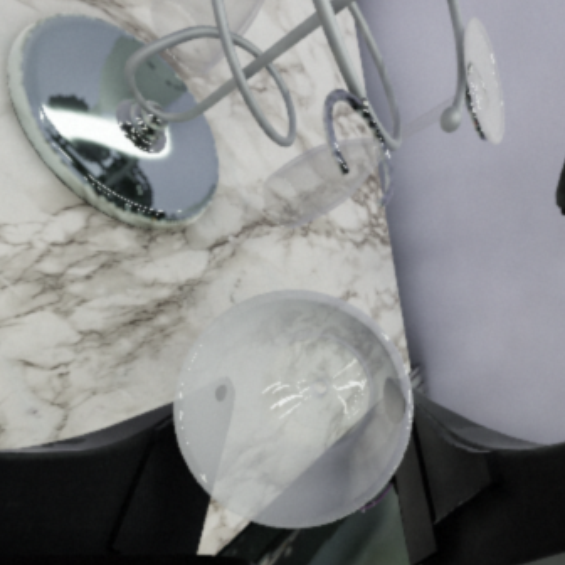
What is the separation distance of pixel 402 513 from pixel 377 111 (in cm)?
73.6

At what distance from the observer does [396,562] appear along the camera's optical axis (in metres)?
0.510

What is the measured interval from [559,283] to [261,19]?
56.7 cm

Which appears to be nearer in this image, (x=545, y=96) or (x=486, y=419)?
(x=545, y=96)

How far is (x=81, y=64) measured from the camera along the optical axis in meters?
0.325

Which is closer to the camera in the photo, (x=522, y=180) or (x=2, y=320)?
(x=2, y=320)

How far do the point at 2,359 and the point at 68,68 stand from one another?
8.16 inches

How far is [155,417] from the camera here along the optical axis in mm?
93

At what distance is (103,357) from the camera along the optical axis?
0.974ft

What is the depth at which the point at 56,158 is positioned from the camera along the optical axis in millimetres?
302

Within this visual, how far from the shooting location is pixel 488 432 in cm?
6.7

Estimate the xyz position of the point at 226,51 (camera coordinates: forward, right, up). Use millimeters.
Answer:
(216, -20, 105)

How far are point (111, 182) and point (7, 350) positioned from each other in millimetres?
143

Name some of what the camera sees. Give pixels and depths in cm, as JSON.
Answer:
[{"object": "silver wine glass rack", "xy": [145, 125], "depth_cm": 32.9}, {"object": "clear wine glass", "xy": [258, 382], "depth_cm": 14.5}]

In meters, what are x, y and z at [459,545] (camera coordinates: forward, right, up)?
(0.058, 0.043, -0.064)

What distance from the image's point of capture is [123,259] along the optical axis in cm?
32.8

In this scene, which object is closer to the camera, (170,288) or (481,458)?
(481,458)

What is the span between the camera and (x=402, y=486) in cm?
9.7
